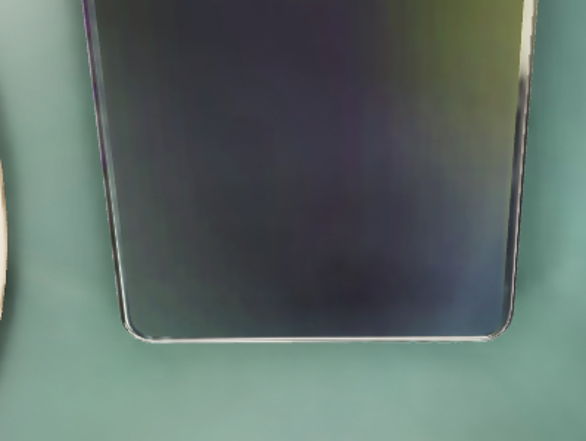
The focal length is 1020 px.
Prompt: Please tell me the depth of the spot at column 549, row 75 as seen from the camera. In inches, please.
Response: 6.7 in.

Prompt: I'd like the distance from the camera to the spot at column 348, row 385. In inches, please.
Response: 7.8 in.

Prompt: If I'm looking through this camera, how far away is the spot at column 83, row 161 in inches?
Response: 7.1 in.

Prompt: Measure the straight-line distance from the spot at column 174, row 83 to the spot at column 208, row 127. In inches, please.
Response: 0.4 in.

